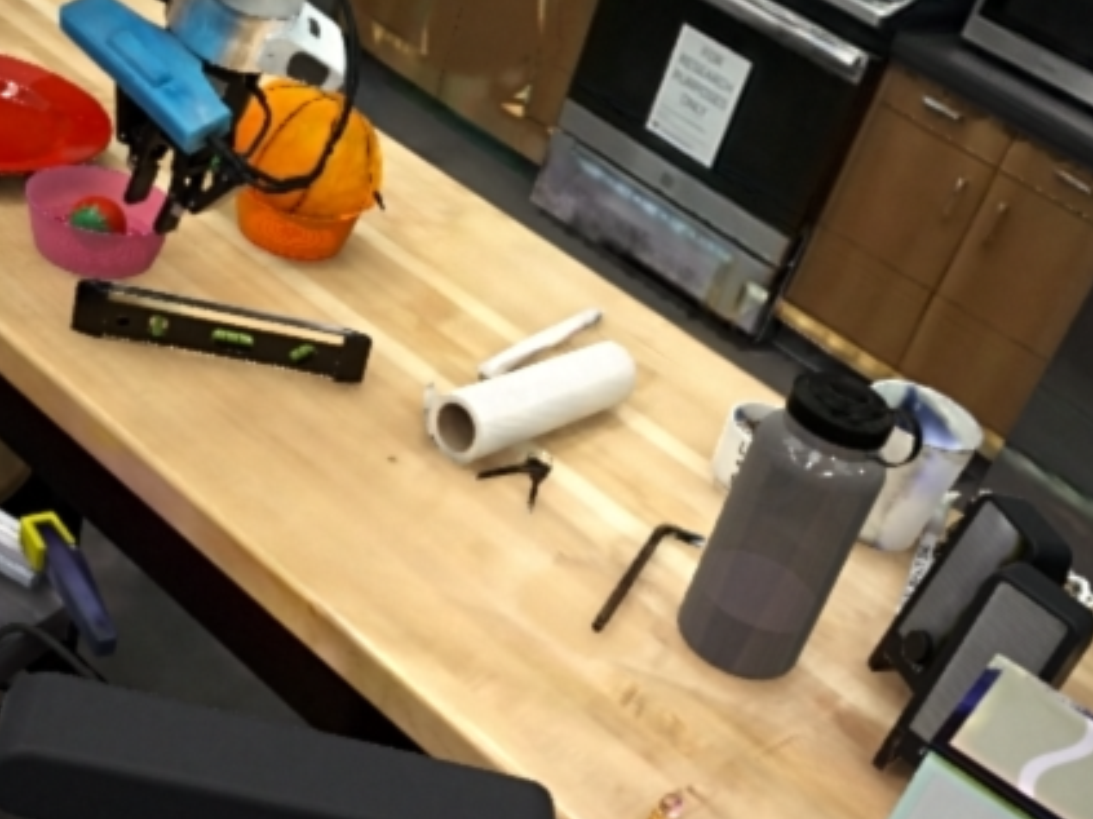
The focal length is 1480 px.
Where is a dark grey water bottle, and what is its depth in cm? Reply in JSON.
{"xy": [755, 567], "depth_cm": 98.6}
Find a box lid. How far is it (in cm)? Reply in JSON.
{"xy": [1037, 722], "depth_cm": 82.2}
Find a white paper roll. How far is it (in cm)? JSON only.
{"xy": [611, 375], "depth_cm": 124.2}
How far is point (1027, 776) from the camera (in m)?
0.779
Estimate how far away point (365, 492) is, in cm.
107.9
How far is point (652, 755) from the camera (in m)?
0.943
